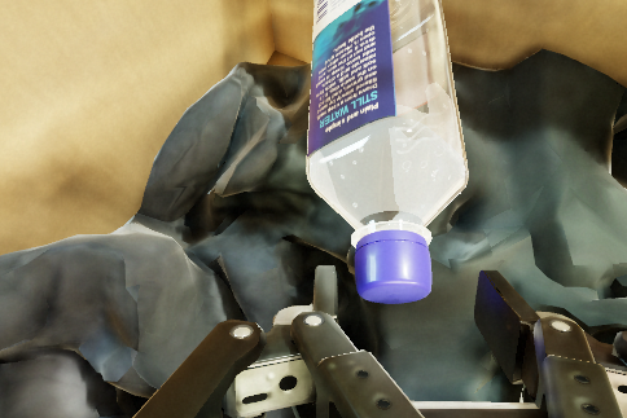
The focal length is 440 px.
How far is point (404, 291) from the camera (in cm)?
16.8
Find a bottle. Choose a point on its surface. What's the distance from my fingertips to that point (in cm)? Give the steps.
Where the fingertips would meet: pixel (403, 287), depth ≈ 16.7 cm
Bottle: pixel (375, 162), depth ≈ 17.0 cm
Ahead = object depth − fingertip depth = 17.0 − 16.7 = 0.3 cm
Right of the fingertips ≈ -1.0 cm
Down from the fingertips ≈ -4.8 cm
Total distance = √(ahead² + right² + down²) = √(0.3² + (-1.0)² + (-4.8)²) = 4.9 cm
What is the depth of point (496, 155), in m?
0.255
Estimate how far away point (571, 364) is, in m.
0.094
